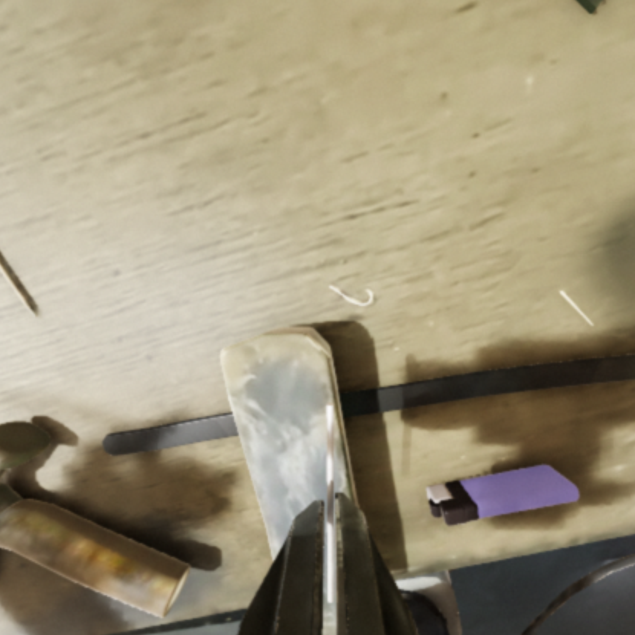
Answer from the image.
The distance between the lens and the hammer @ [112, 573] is 129 mm.
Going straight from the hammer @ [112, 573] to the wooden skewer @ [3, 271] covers 194 mm.
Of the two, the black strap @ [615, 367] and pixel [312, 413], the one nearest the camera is pixel [312, 413].
